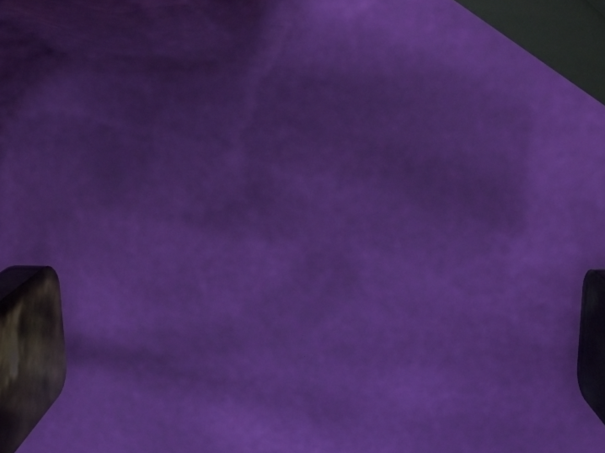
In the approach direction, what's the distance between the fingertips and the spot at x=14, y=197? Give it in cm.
1.2
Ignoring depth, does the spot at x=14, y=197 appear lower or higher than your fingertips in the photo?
higher
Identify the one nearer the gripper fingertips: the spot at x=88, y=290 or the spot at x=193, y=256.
spot at x=193, y=256
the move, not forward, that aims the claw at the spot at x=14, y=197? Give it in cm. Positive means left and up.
(+6.2, +1.5)
